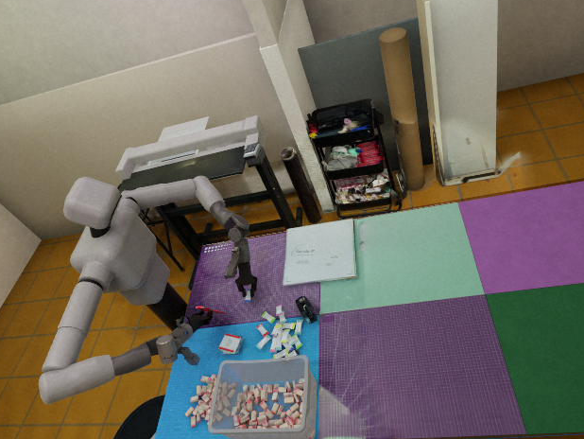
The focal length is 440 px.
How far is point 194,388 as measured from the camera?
1632 millimetres

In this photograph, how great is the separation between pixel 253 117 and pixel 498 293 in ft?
5.103

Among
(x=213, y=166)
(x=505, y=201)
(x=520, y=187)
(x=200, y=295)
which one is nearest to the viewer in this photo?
(x=505, y=201)

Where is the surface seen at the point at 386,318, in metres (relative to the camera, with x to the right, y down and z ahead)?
(0.338, 0.355, 1.578)

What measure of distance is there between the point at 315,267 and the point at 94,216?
85.9 centimetres

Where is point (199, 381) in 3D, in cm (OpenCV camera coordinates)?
(-34.3, 60.4, 164.2)

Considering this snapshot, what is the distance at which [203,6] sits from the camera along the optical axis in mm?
2339

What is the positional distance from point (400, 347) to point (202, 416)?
724 mm

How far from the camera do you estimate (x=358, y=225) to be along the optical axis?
1.907 metres

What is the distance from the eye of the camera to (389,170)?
2.799 meters

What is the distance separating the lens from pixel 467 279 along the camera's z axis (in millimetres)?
1579

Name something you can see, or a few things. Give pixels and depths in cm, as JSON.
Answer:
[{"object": "purple cutting mat", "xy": [524, 249], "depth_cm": 158.8}, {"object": "blue cutting mat", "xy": [206, 341], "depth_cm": 175.4}, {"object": "clear plastic bin", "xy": [231, 375], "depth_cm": 152.5}, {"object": "light green mat", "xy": [409, 243], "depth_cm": 176.1}, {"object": "black rolling cart", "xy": [352, 148], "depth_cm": 283.9}]

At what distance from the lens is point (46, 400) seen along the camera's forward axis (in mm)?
1227

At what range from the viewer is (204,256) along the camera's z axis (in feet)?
6.810

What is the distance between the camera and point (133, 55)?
2.591 meters

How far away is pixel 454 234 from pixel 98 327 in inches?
100.40

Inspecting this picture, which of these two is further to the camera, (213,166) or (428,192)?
(428,192)

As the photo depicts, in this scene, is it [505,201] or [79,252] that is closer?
[79,252]
